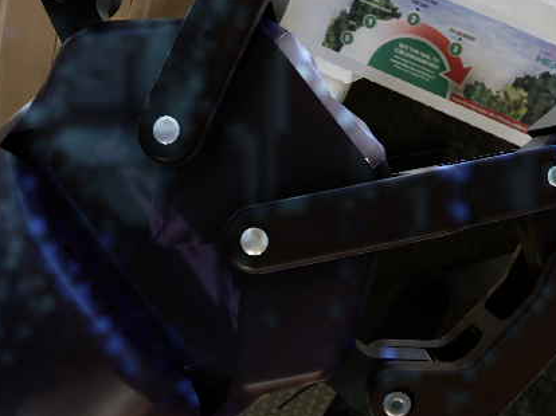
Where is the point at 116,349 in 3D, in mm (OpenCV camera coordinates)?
(-26, 23, 106)

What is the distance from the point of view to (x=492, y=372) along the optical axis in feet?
0.402

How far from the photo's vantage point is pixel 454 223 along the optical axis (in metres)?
0.118

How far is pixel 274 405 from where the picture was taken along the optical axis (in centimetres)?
155.0

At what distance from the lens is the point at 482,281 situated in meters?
1.145

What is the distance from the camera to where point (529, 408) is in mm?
1281

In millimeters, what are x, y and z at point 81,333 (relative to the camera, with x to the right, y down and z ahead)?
(-31, 20, 103)

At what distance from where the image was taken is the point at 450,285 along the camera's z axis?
3.849 feet

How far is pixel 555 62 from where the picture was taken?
490 millimetres

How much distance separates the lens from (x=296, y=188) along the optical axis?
4.92 inches

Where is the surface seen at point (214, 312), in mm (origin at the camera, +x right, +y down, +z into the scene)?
(-12, 19, 127)

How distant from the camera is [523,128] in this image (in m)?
0.518
